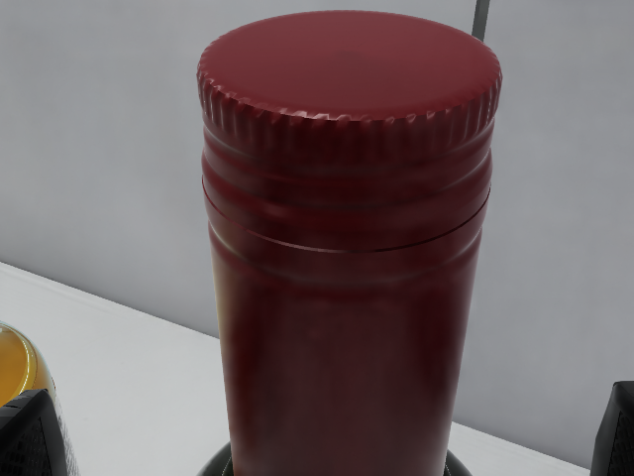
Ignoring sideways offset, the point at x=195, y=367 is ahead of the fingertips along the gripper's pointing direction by 8.4 inches.
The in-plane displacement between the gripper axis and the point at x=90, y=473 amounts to 4.0 inches to the left and 5.2 inches down.
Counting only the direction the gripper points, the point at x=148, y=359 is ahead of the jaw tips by 8.6 inches.
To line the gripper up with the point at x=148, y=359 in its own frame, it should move 3.5 inches to the left and 4.5 inches down.
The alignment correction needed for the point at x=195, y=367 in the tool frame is 2.5 inches to the left and 4.6 inches down.
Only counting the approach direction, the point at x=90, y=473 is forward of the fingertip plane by 6.0 inches.
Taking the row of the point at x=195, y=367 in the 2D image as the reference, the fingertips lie below it.
